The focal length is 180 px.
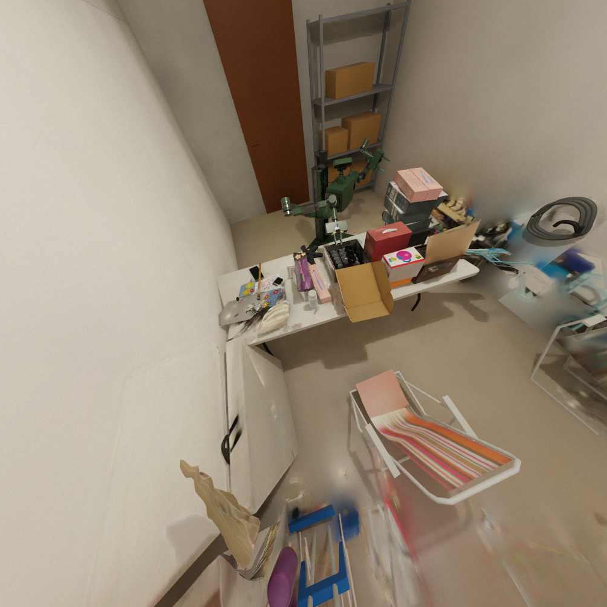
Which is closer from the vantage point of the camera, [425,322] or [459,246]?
[459,246]

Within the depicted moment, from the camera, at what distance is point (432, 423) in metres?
1.109

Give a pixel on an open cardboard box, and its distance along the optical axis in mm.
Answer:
(362,301), 1190 mm

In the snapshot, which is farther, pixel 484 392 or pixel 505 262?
pixel 484 392

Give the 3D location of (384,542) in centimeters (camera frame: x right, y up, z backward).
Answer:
(48.6, -143.6, -106.4)

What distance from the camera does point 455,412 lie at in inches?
39.39

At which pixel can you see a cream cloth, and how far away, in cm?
[269, 322], 112.2 cm

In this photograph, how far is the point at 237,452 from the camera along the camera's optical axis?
2.561ft

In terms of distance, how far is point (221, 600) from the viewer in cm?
61.4

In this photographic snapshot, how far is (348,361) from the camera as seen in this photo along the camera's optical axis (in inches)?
65.95

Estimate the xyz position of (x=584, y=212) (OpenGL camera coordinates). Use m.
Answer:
(1.825, 0.594, -1.153)

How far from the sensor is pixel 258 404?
3.288 feet

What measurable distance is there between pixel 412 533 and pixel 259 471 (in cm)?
110.2

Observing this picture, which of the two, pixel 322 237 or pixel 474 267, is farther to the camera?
pixel 322 237

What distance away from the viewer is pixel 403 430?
115.8cm

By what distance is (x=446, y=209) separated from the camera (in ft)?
6.471

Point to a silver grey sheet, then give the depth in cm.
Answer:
[224,317], 125.8 cm

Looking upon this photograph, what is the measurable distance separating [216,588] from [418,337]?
6.251 feet

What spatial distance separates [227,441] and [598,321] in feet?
7.069

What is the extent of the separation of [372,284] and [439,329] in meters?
1.081
